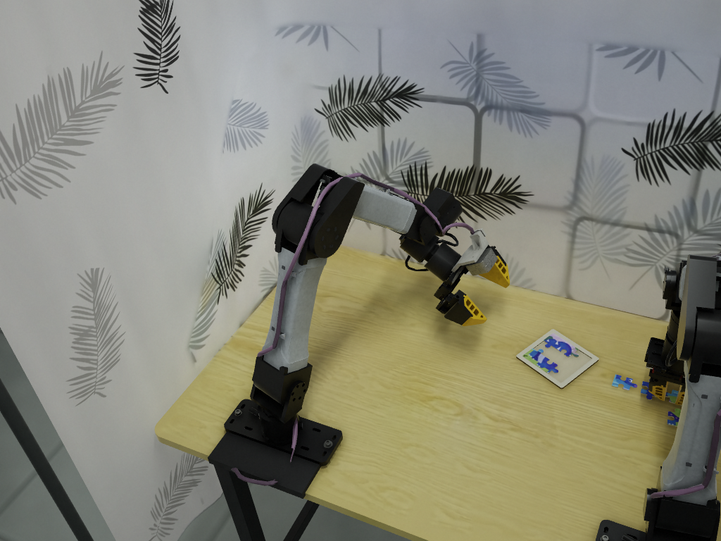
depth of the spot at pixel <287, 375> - 1.19 m.
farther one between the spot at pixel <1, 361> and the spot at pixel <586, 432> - The spot at pixel <1, 361>.
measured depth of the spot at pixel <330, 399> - 1.36 m.
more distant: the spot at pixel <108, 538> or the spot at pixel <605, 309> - The spot at pixel <108, 538>.
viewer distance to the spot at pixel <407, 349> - 1.43 m.
